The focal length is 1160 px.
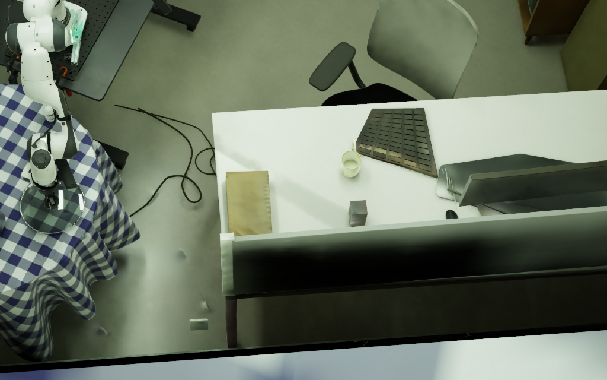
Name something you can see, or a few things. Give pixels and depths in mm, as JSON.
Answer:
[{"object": "keyboard", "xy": [398, 138], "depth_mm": 4645}, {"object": "screen", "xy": [487, 193], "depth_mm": 4236}, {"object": "small grey box", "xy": [354, 210], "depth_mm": 4389}, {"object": "mug", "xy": [351, 162], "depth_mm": 4593}, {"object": "desk chair", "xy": [433, 34], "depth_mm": 4682}]

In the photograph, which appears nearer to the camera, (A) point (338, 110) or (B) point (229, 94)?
(A) point (338, 110)

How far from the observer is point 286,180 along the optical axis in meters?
4.56

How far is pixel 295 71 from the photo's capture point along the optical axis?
5628 millimetres

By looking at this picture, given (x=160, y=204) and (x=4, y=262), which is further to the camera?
(x=160, y=204)

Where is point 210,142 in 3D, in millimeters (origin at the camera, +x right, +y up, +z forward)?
(-437, 222, 5446)

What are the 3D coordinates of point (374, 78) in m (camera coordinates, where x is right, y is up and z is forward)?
(0.345, 0.541, 5.633)

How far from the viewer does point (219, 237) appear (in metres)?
5.25

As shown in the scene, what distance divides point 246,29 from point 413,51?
119.1 cm

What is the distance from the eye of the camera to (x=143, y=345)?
502.3 centimetres

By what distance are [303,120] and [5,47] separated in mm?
1249

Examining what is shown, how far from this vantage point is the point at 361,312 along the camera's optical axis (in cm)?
513.3

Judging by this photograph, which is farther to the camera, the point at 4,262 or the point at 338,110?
the point at 338,110

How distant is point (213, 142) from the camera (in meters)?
5.45

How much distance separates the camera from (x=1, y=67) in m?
5.56

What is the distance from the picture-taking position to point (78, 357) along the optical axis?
16.359 feet

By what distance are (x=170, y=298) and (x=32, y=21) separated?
1.52 m

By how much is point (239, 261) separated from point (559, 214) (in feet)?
3.63
